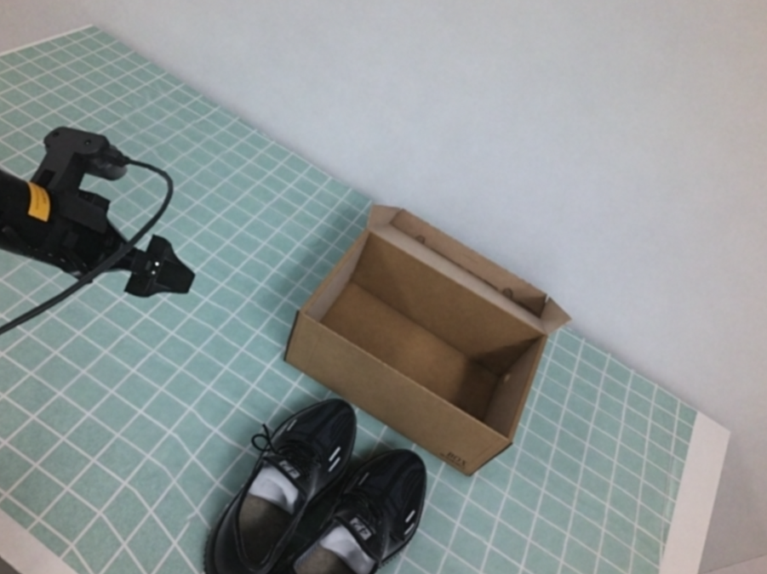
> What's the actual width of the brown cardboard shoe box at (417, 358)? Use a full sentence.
Width-wise, the brown cardboard shoe box at (417, 358) comes in at 32.2 cm.
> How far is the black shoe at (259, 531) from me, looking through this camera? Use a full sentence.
From the viewpoint of this photo, the black shoe at (259, 531) is 63.1 cm away.
